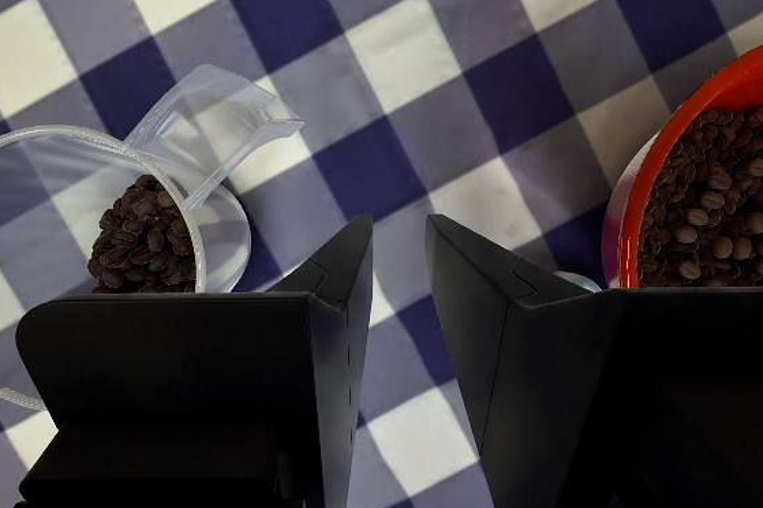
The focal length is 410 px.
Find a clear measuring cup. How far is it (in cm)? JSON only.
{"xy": [51, 189], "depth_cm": 15.0}
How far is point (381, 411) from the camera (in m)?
0.209
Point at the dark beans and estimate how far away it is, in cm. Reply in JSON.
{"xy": [164, 241], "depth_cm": 17.6}
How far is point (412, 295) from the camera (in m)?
0.205
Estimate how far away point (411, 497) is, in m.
0.212
